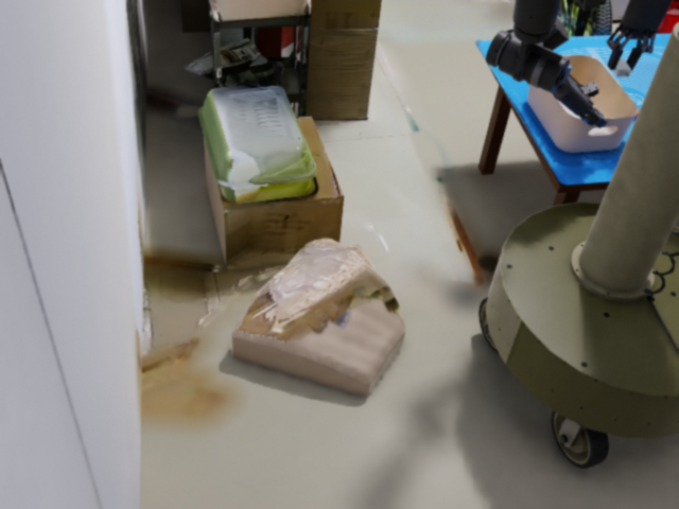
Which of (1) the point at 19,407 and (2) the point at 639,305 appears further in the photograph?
(2) the point at 639,305

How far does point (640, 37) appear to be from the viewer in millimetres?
1933

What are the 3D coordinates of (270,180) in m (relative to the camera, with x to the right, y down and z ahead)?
(-0.179, -0.190, 2.050)

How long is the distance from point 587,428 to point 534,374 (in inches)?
6.86

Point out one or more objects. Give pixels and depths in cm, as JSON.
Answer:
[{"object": "green container", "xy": [260, 155], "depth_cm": 201.2}]

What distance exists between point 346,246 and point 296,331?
0.284m

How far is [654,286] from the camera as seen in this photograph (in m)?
1.822

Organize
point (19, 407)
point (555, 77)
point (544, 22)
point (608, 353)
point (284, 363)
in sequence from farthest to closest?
point (284, 363), point (608, 353), point (555, 77), point (544, 22), point (19, 407)

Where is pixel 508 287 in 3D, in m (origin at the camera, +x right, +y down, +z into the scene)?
(0.381, 0.075, 1.785)

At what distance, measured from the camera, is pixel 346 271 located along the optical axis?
2011 millimetres

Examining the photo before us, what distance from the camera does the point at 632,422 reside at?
5.496ft

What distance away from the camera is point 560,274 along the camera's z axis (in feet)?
5.997

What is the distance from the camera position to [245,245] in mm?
2179

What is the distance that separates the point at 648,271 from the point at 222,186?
1.044 m

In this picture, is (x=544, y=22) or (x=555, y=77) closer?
(x=544, y=22)

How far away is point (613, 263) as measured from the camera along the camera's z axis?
1.734m

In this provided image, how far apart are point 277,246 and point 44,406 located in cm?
138.8

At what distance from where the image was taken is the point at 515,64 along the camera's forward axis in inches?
56.05
